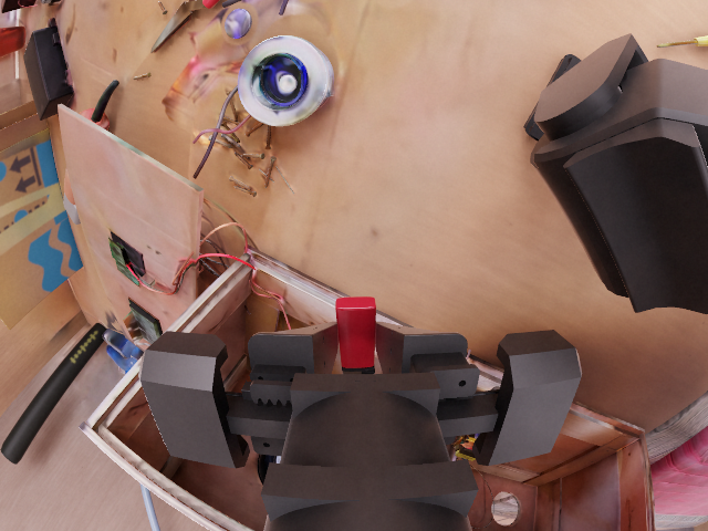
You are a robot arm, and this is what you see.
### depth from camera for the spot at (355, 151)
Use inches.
about 10.0 inches

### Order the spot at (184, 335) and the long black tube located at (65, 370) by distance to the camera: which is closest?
the spot at (184, 335)

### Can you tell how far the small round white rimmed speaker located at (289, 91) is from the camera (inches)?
about 8.4 inches

